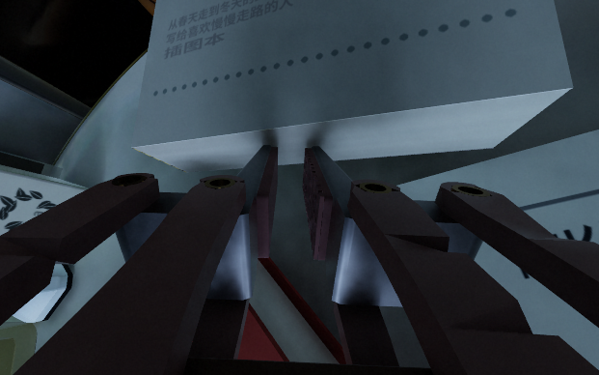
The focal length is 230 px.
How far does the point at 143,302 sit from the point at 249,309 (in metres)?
0.080

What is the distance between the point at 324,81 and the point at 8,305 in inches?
3.87

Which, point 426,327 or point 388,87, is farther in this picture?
point 388,87

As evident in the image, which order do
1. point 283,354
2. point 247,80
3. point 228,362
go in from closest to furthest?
point 228,362, point 283,354, point 247,80

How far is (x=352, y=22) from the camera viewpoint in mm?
97

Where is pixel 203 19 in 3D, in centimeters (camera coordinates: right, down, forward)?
(-5.1, -8.6, 12.1)

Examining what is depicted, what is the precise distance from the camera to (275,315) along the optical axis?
0.337 feet

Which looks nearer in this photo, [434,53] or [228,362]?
[228,362]

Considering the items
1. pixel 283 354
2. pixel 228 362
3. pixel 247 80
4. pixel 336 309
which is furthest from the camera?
pixel 247 80

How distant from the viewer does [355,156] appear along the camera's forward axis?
12.2 cm

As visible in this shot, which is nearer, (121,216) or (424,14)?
(121,216)

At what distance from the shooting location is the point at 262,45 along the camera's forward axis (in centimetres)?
10.6

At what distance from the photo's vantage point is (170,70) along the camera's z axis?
11.8cm

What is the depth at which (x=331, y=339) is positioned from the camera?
109 mm

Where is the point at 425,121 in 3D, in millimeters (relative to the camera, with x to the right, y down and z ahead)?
(45, -23, 90)

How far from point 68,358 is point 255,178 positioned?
0.170 ft

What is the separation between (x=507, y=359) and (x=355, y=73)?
0.302 ft

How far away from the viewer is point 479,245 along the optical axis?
4.8cm

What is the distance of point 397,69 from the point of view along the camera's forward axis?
0.288ft

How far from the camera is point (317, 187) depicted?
0.062 m

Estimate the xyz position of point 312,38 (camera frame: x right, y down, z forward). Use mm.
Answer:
(4, -61, 100)

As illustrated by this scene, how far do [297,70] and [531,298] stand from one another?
0.430 ft
